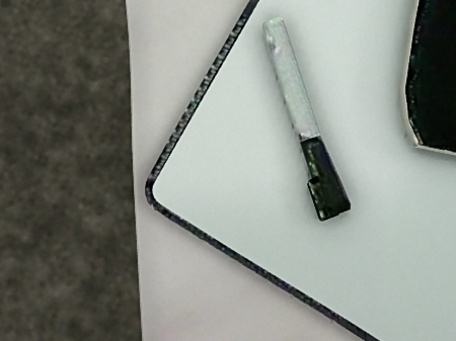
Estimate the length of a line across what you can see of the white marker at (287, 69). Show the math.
Real size ~ 6.7 cm
Opposite edges: (271, 19), (310, 138)
Size in the image = sqrt((310 - 271)**2 + (138 - 19)**2) = 125 px
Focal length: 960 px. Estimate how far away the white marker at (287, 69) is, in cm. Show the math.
Depth = focal length * real size / size in the image = 960 * 6.7 / 125 = 51.5 cm
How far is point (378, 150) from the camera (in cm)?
52.0
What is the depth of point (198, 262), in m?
0.512
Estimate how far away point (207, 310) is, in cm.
51.0
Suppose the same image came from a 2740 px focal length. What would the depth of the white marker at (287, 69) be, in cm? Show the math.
Depth = focal length * real size / size in the image = 2740 * 6.7 / 125 = 146.9 cm
